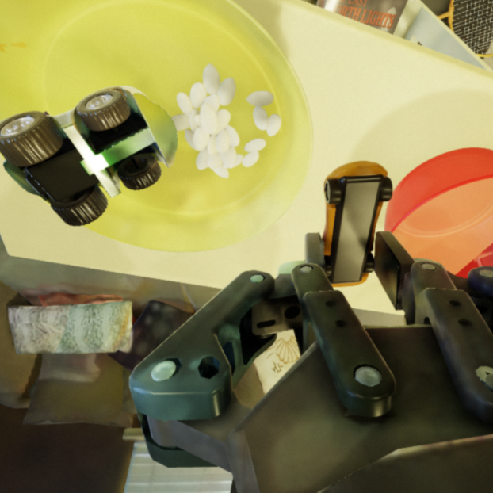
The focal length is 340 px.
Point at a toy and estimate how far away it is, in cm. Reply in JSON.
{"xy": [86, 133], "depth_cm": 18.4}
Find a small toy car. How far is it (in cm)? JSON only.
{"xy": [351, 246], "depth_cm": 16.0}
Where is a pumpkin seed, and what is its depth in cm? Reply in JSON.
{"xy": [205, 110], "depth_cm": 20.2}
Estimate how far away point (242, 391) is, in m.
1.854
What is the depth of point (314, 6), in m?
0.181
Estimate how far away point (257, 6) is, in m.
0.171
